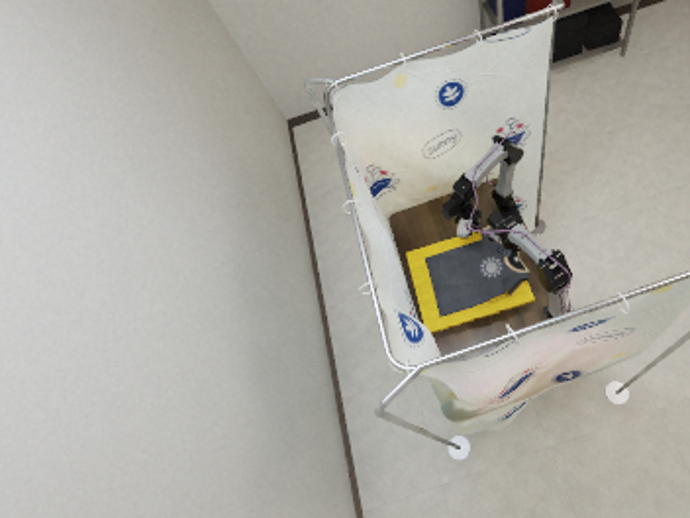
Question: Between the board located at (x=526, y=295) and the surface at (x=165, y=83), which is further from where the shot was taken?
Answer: the surface at (x=165, y=83)

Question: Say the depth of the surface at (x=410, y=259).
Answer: 1.87 m

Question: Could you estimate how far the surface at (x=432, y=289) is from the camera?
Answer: 1.77 m

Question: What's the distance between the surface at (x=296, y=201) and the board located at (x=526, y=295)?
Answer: 1.95 m

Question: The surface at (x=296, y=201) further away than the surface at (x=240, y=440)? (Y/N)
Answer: Y

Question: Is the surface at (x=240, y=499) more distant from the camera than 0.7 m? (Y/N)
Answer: Y

